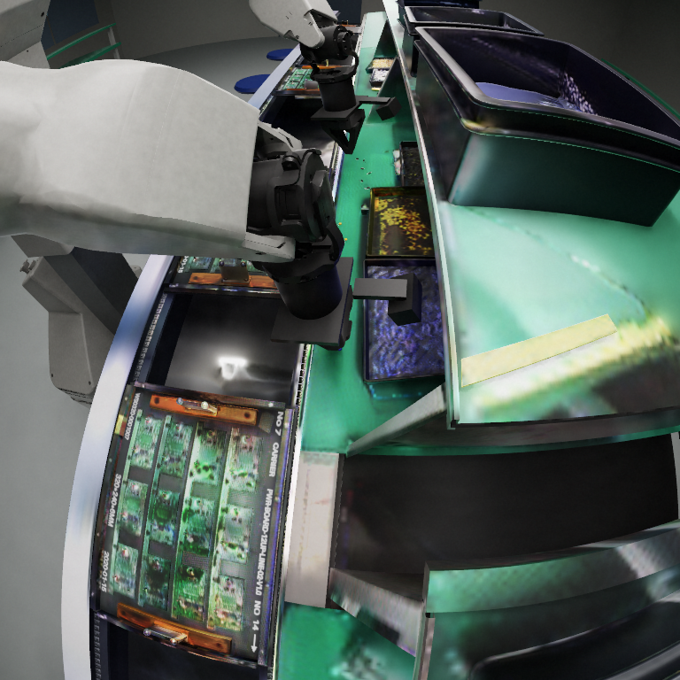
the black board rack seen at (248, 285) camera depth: 46.5 centimetres
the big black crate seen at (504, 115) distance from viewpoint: 17.0 centimetres
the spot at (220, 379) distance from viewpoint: 52.2 centimetres
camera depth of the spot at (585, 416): 16.6 centimetres
